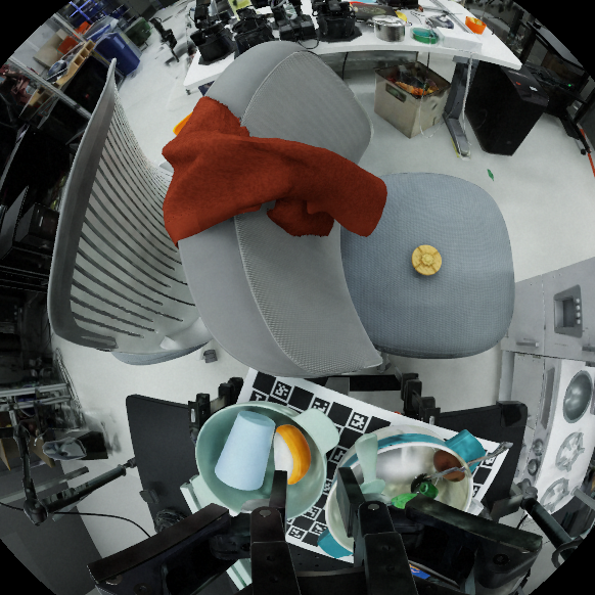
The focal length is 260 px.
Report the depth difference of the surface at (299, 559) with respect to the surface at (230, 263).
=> 0.039m
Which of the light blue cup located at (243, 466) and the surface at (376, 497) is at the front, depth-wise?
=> the surface at (376, 497)
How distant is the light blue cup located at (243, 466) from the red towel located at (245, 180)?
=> 0.235m
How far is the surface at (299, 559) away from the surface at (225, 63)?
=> 1.223m
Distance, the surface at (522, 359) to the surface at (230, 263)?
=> 0.991m
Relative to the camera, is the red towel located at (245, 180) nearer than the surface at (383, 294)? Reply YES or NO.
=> YES
